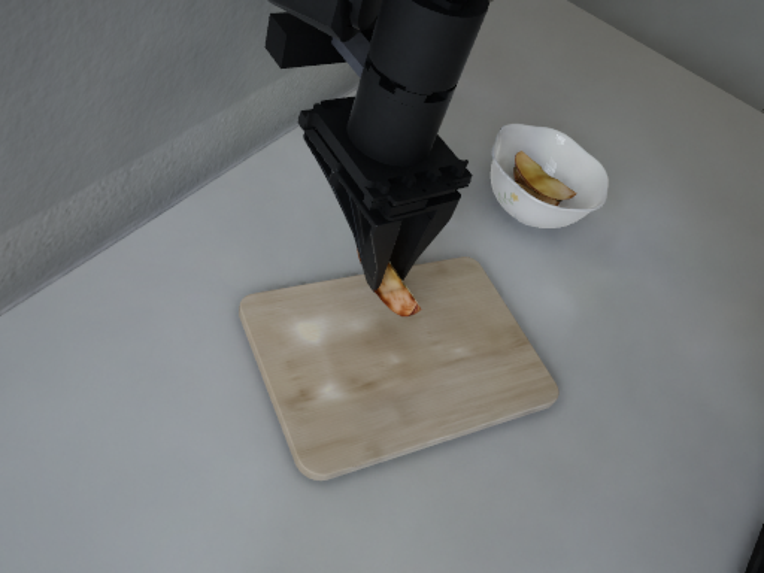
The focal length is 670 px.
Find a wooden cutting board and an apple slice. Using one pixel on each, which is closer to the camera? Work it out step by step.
Wooden cutting board: pixel (343, 357), depth ≈ 49.6 cm
Apple slice: pixel (560, 193), depth ≈ 65.4 cm
Compare the depths: 49.6 < 65.4
Closer: wooden cutting board
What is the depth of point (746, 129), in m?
0.937
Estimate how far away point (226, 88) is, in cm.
52.8
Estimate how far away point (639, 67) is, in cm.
96.5
